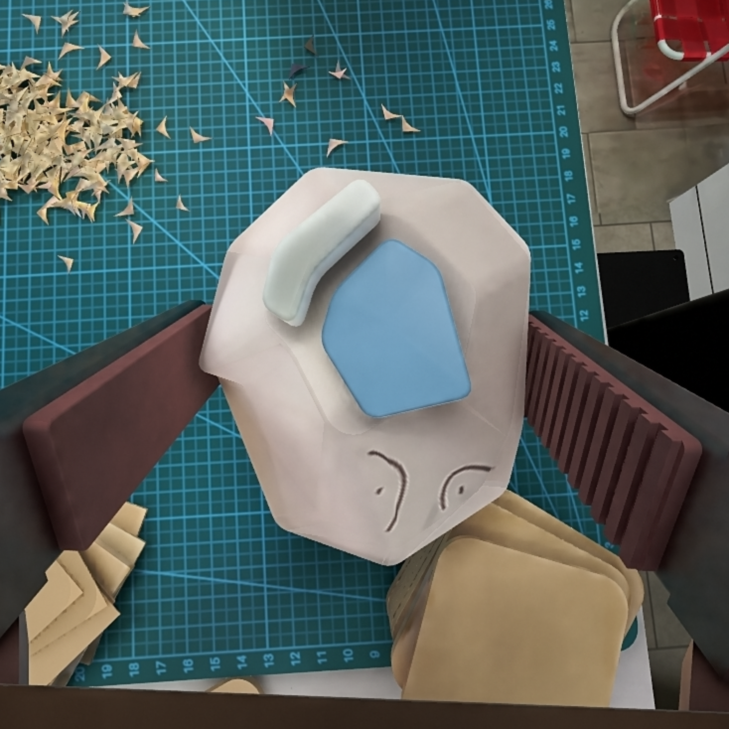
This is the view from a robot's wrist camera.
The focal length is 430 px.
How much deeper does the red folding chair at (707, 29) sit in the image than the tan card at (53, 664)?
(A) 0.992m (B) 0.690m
A

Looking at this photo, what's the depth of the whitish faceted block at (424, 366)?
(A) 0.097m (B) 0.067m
B

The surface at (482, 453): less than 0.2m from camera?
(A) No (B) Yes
B

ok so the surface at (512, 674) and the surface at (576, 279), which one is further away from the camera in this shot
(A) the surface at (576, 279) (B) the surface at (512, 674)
A

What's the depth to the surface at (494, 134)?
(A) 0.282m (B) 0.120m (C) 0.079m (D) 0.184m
D

